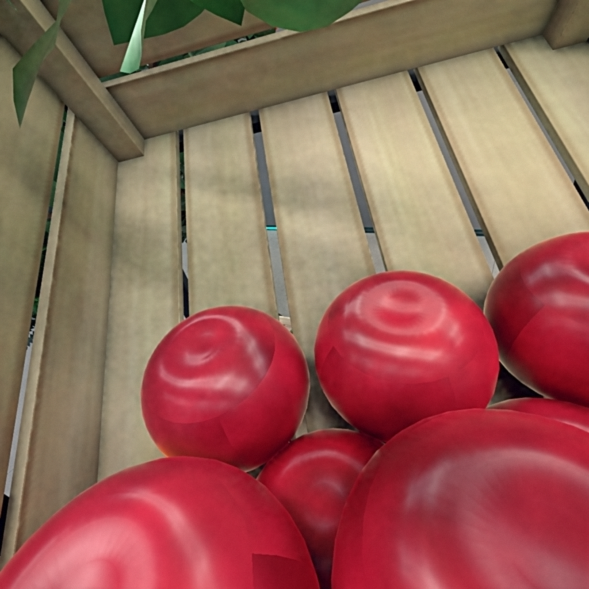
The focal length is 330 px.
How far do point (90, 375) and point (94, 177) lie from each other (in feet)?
0.534

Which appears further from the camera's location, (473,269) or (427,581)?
(473,269)

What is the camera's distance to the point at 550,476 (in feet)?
0.217

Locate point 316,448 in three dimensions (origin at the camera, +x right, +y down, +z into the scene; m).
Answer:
(0.009, 0.068, 0.144)

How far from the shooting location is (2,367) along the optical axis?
0.168 m

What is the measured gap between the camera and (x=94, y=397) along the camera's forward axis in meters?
0.225

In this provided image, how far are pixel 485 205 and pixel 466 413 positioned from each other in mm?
200

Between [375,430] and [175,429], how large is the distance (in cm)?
8.6

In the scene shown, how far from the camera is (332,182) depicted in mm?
266

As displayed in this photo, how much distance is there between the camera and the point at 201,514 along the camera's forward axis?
77 mm

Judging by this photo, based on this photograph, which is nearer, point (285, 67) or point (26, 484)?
point (26, 484)

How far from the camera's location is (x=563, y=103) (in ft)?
0.838

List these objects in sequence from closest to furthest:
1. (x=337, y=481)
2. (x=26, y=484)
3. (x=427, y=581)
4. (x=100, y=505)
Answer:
(x=427, y=581), (x=100, y=505), (x=337, y=481), (x=26, y=484)

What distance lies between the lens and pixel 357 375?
139 mm

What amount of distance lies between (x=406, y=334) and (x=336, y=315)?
3.4cm

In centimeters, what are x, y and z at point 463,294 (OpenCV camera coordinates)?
(7.9, 0.0, 15.3)

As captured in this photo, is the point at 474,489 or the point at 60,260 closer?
the point at 474,489

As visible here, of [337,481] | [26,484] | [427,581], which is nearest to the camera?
[427,581]

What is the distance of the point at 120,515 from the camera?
7.8cm

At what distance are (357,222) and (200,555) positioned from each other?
221 millimetres

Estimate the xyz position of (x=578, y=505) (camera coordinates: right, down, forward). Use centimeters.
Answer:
(5.3, 4.0, 6.2)

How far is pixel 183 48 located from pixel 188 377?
0.823 feet

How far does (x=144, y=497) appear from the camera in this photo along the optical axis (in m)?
0.081
